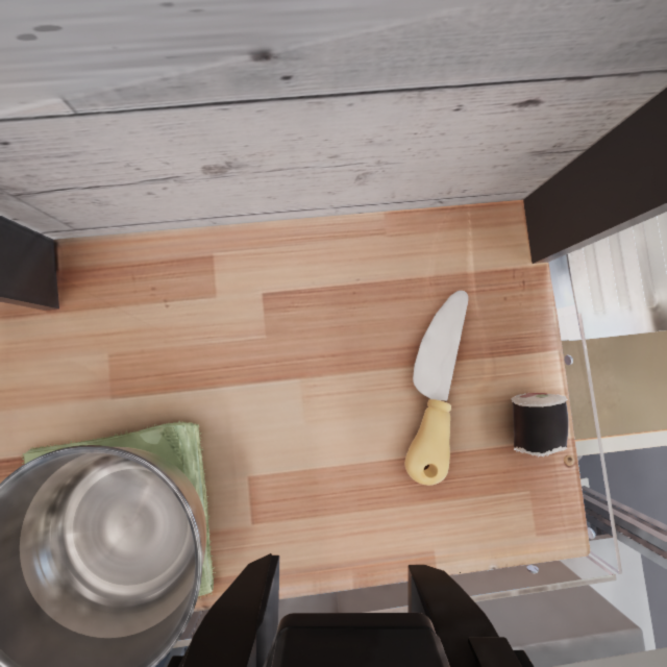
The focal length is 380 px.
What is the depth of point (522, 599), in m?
0.497
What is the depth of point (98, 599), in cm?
22.7
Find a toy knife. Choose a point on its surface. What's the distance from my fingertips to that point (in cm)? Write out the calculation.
Where the fingertips would meet: pixel (344, 595), depth ≈ 12.7 cm
Toy knife: pixel (441, 341), depth ≈ 25.1 cm
Ahead = object depth - fingertip depth = 25.1 - 12.7 = 12.4 cm
Right of the fingertips ≈ 6.8 cm
Down from the fingertips ≈ -8.3 cm
Total distance = √(ahead² + right² + down²) = √(12.4² + 6.8² + (-8.3)²) = 16.4 cm
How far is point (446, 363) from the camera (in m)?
0.249
